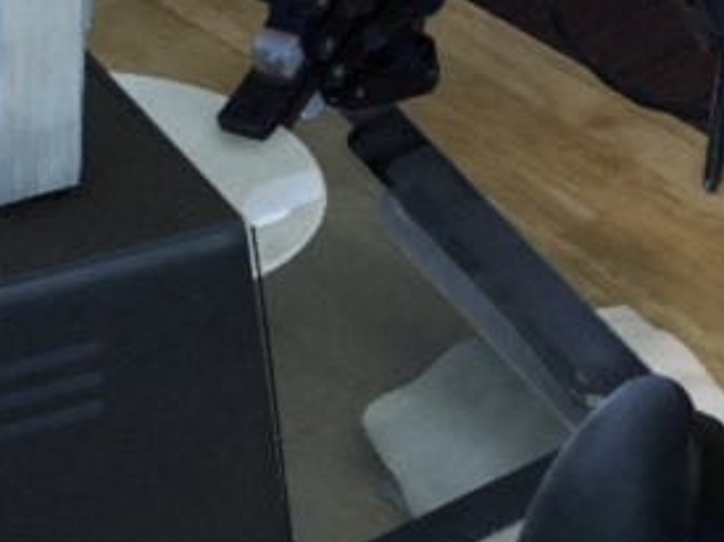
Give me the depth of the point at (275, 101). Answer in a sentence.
By my estimate, the point at (275, 101) is 2.45m from the camera.
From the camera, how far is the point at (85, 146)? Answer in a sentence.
The point at (85, 146) sits 2.29m from the camera.
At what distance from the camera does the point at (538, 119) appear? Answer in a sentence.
The camera sees the point at (538, 119) at a depth of 2.72m.
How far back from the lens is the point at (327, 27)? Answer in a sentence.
The photo places the point at (327, 27) at a depth of 2.46m.
